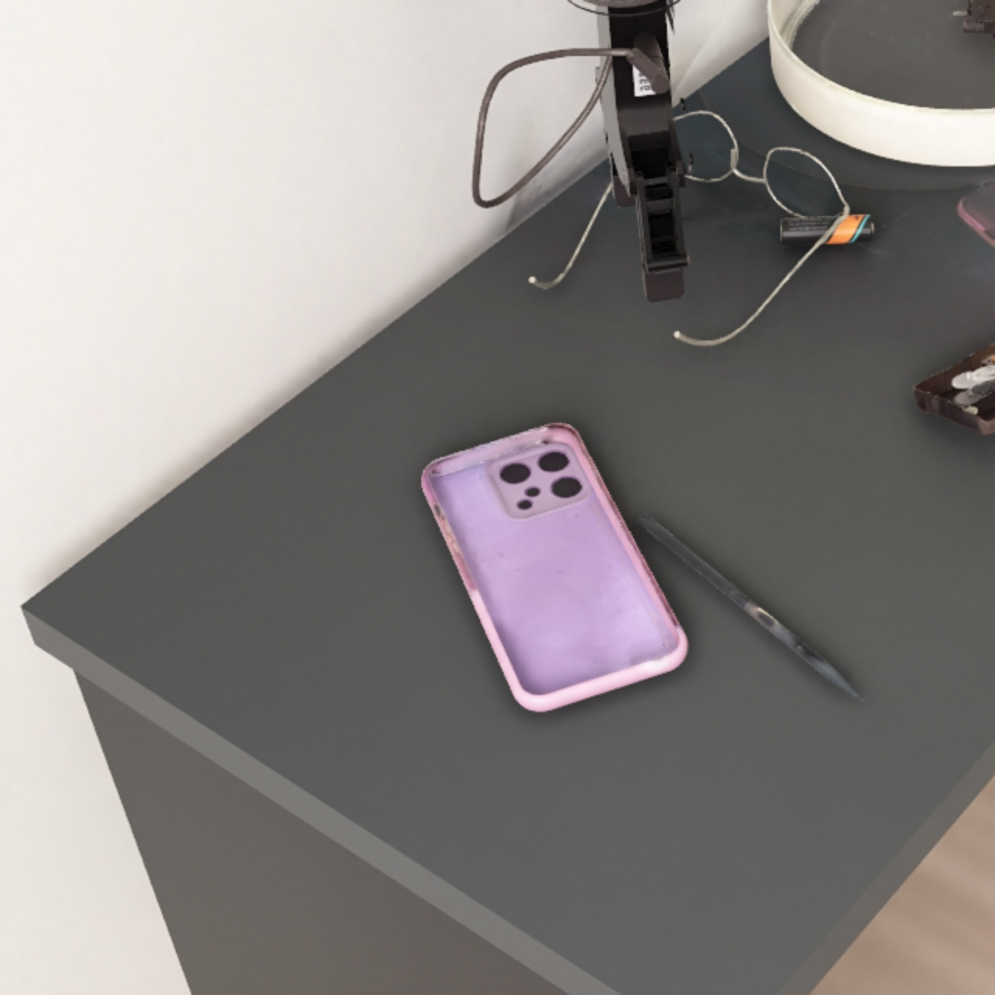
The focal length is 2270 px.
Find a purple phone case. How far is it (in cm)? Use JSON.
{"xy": [582, 579], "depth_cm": 101.1}
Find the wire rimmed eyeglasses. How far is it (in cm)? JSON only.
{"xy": [792, 167], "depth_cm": 117.9}
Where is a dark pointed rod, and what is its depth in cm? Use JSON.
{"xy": [816, 661], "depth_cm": 97.0}
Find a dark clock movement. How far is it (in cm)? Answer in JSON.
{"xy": [967, 384], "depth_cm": 107.0}
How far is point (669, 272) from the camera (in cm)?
104.7
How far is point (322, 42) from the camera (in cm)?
105.7
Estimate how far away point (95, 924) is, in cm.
117.4
